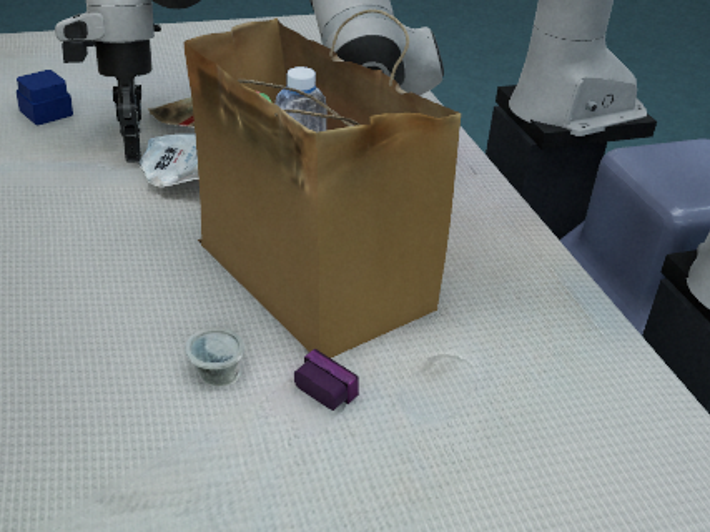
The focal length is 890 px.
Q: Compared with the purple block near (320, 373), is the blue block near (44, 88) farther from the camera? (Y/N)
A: Y.
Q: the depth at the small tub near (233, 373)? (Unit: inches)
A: Looks like 36.6 inches.
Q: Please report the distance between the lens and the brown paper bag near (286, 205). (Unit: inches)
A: 36.0 inches, roughly.
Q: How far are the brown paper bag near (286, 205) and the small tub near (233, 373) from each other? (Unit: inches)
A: 7.3 inches or so.
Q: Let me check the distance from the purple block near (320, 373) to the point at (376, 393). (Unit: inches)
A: Somewhere around 2.7 inches.
